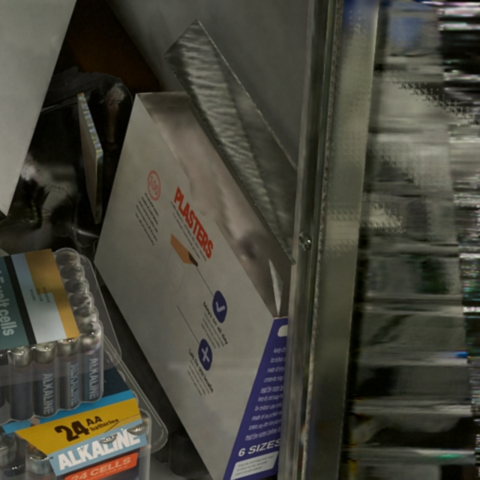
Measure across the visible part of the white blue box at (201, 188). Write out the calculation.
Actual size ≈ 16.8 cm
Edges: (181, 421), (214, 42)
Size in pixels = √((214 - 181)² + (421 - 42)²) = 380 px
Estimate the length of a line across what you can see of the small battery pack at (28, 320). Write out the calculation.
Actual size ≈ 7.5 cm
Edges: (12, 255), (53, 414)
Size in pixels = √((53 - 12)² + (414 - 255)²) = 164 px
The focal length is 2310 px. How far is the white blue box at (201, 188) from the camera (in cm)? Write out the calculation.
Depth = focal length × actual size / size in pixels = 2310 × 16.8 / 380 = 102.1 cm
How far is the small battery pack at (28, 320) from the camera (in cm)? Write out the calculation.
Depth = focal length × actual size / size in pixels = 2310 × 7.5 / 164 = 105.6 cm
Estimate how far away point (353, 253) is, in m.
0.863
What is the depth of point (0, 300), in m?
1.012
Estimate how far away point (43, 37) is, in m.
1.116
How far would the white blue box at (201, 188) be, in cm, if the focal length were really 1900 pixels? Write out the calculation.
Depth = focal length × actual size / size in pixels = 1900 × 16.8 / 380 = 84.0 cm
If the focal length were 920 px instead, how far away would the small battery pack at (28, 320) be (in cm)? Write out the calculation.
Depth = focal length × actual size / size in pixels = 920 × 7.5 / 164 = 42.1 cm
